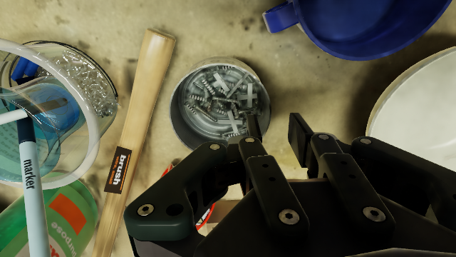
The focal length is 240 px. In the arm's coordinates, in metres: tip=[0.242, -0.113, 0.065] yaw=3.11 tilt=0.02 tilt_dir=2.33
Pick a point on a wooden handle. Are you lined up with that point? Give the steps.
Wooden handle: at (162, 50)
Going straight down, the gripper lands at: (260, 98)
Error right in the image: about -0.081 m
Error up in the image: about 0.047 m
Image right, in the arm's axes = (cos(yaw), sin(yaw)) = (cos(3.11), sin(3.11)) = (-1.000, 0.032)
Image up, in the arm's axes = (-sin(yaw), cos(yaw)) = (-0.032, -1.000)
Move = error right * image right + error up * image up = -0.081 * (-1.000, 0.032) + 0.047 * (-0.032, -1.000) = (0.079, -0.050) m
Goal = tip + move = (0.242, -0.113) + (0.079, -0.050) = (0.321, -0.163) m
Length of the move = sqrt(0.079^2 + (-0.050)^2) = 0.093 m
Lined up (within 0.02 m)? 0.093 >= 0.02, so no
